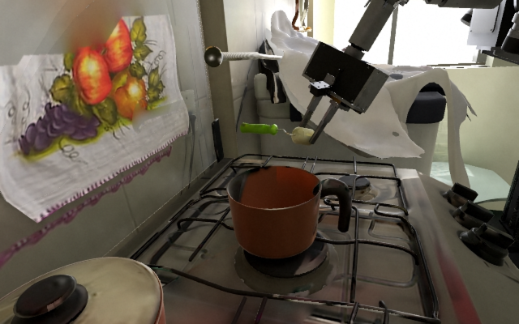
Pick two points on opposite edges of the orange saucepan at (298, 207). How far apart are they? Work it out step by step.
Actual size ≈ 18.1 cm
Endpoints: (232, 220), (351, 197)
Size in pixels = √((351 - 232)² + (220 - 197)²) = 121 px
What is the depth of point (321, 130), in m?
0.593
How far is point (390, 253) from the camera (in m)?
0.465
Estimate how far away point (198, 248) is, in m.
0.447
